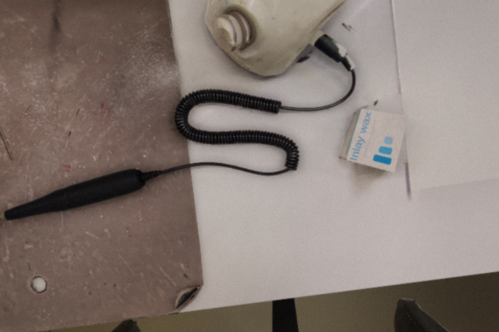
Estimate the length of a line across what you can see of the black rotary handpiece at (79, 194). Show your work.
Actual size ≈ 2.7 cm
Edge pixels: (77, 183), (83, 206)
Size in pixels = √((83 - 77)² + (206 - 183)²) = 24 px
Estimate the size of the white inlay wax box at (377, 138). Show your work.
Actual size ≈ 6.3 cm
Edge pixels: (346, 130), (401, 144)
Size in pixels = √((401 - 346)² + (144 - 130)²) = 57 px
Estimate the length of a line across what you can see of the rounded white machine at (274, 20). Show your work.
Actual size ≈ 12.5 cm
Edge pixels: (204, 20), (328, 20)
Size in pixels = 328 - 204 = 124 px
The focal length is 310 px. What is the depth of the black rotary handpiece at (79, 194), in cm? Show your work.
Depth = focal length · actual size / size in pixels = 310 · 2.7 / 24 = 34.9 cm
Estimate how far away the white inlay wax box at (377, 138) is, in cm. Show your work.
Depth = focal length · actual size / size in pixels = 310 · 6.3 / 57 = 34.3 cm
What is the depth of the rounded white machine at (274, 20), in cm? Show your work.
Depth = focal length · actual size / size in pixels = 310 · 12.5 / 124 = 31.2 cm
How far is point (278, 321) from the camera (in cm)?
54.9
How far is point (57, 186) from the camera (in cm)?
35.9
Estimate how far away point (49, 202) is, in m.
0.335
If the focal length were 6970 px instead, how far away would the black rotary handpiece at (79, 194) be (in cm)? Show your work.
Depth = focal length · actual size / size in pixels = 6970 · 2.7 / 24 = 784.1 cm
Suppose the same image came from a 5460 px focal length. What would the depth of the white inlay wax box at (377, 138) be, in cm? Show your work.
Depth = focal length · actual size / size in pixels = 5460 · 6.3 / 57 = 603.5 cm
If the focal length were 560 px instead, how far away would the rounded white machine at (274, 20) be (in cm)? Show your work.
Depth = focal length · actual size / size in pixels = 560 · 12.5 / 124 = 56.5 cm
